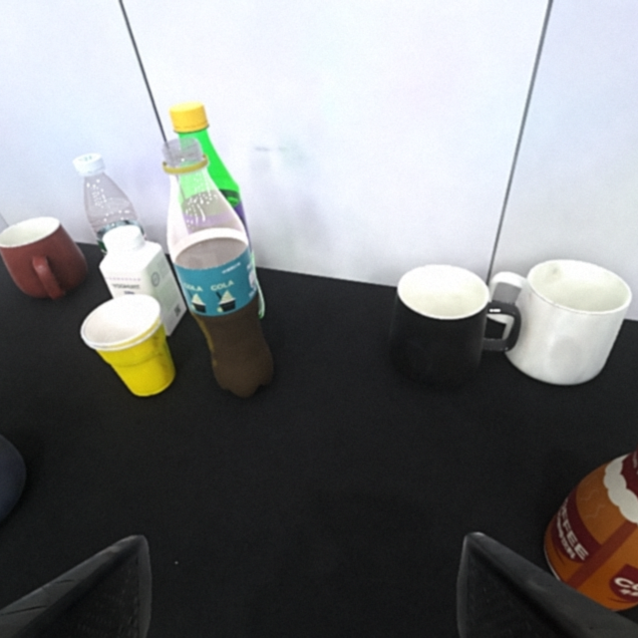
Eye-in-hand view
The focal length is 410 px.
Prompt: Could you tell me whether the cola would fit into a gap 3.2 cm wide? Answer yes or no.
Response: No.

Prompt: Could you tell me whether the cup at (448,308) would fit into a gap 20 cm wide? Answer yes or no.
Response: Yes.

Prompt: Is it the cola or the yellow cup at (147,359) that's farther from the camera?
Response: yellow cup

Prompt: If you measured from the camera, would the red brown cup at (37,250) or the cup at (448,308) be closer?
Response: cup

Prompt: What would a ruler say the cola is, lengthwise? Answer in centimeters.
Response: 22.7

